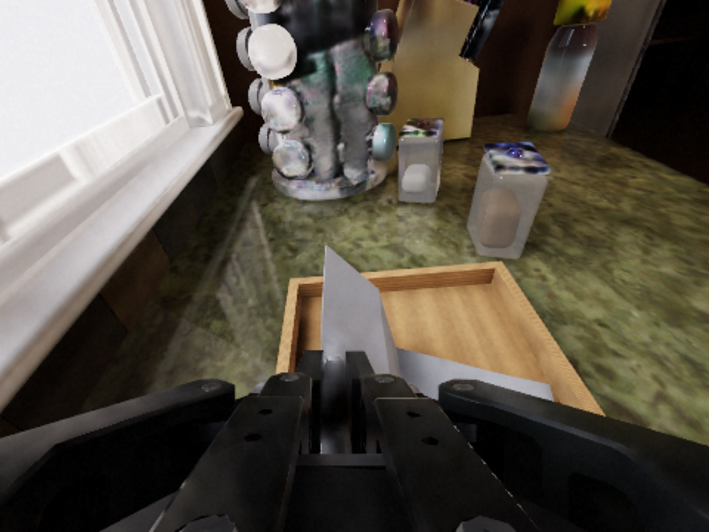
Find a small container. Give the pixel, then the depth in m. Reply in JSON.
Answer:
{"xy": [412, 185], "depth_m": 0.407}

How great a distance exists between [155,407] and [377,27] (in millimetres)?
415

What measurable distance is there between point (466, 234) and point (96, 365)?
0.359 meters

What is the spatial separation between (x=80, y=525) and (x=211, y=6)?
0.713 metres

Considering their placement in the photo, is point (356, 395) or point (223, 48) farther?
point (223, 48)

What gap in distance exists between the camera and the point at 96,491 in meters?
0.058

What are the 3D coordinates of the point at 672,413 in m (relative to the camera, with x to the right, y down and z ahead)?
(0.184, 0.086, 0.207)

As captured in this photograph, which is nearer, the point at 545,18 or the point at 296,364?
the point at 296,364

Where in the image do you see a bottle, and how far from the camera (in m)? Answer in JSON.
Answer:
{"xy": [566, 73], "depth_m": 0.528}

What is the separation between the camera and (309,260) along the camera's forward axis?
34.3 cm

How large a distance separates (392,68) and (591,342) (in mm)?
457

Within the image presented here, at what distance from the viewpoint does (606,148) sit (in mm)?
514

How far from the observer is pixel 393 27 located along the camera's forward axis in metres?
0.367

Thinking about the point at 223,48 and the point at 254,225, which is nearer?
the point at 254,225

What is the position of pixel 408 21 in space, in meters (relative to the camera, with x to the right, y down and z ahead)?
(0.072, -0.349, 0.476)

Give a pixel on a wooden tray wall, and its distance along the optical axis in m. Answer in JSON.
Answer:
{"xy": [559, 362], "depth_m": 0.208}

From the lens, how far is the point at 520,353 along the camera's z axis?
234 mm

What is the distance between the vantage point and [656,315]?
0.265 metres

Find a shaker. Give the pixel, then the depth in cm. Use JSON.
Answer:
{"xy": [501, 220], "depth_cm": 30.0}

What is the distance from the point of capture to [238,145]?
0.628 metres

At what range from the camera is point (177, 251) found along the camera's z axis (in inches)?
14.52
